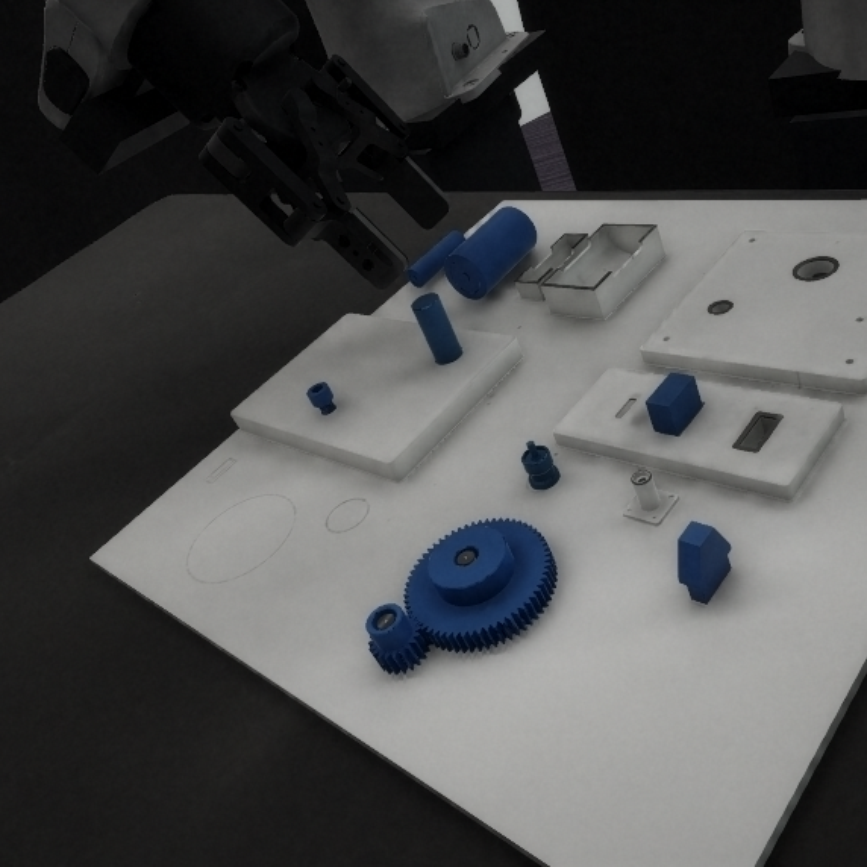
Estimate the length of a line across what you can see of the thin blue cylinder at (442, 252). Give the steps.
Physical span ≈ 5.1 cm
Edges: (410, 282), (463, 235)
Span in pixels = √((463 - 410)² + (282 - 235)²) = 71 px
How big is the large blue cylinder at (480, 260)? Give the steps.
Physical span ≈ 6.6 cm
Edges: (454, 287), (527, 215)
Span in pixels = √((527 - 454)² + (287 - 215)²) = 103 px
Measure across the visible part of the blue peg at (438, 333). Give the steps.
Physical span ≈ 3.9 cm
Edges: (422, 295), (451, 361)
Span in pixels = √((451 - 422)² + (361 - 295)²) = 72 px
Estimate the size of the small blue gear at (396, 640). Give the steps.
Physical span ≈ 2.7 cm
Edges: (377, 607), (413, 667)
Span in pixels = √((413 - 377)² + (667 - 607)²) = 70 px
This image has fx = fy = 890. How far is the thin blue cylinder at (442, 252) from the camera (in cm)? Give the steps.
Depth = focal length × physical span / span in pixels = 890 × 5.1 / 71 = 63.9 cm
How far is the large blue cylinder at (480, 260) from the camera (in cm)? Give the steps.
Depth = focal length × physical span / span in pixels = 890 × 6.6 / 103 = 57.0 cm
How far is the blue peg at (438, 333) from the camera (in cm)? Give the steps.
Depth = focal length × physical span / span in pixels = 890 × 3.9 / 72 = 48.2 cm
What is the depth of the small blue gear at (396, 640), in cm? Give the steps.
Depth = focal length × physical span / span in pixels = 890 × 2.7 / 70 = 34.3 cm
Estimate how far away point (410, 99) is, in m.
0.856
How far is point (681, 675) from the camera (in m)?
0.299
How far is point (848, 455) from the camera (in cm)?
34.7
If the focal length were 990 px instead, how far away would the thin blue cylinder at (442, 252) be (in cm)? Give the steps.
Depth = focal length × physical span / span in pixels = 990 × 5.1 / 71 = 71.1 cm
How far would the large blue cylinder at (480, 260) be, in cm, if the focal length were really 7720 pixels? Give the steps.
Depth = focal length × physical span / span in pixels = 7720 × 6.6 / 103 = 494.7 cm
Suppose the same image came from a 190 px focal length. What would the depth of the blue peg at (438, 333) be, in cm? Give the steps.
Depth = focal length × physical span / span in pixels = 190 × 3.9 / 72 = 10.3 cm
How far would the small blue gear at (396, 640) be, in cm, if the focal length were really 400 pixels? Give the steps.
Depth = focal length × physical span / span in pixels = 400 × 2.7 / 70 = 15.4 cm
